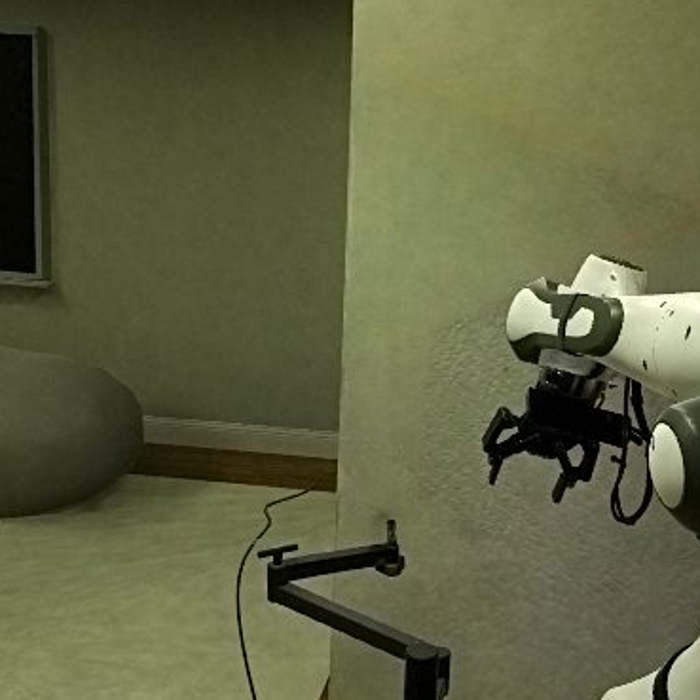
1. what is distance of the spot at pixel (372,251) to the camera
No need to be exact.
169 centimeters
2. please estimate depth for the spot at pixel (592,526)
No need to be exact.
171 centimeters
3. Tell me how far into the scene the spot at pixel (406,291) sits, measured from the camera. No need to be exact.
169 centimeters
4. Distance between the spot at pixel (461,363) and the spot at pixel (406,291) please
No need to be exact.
15 centimeters
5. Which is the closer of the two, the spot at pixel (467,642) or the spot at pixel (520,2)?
the spot at pixel (520,2)
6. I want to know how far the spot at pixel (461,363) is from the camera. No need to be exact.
170 centimeters
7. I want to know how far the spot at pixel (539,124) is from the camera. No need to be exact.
159 centimeters
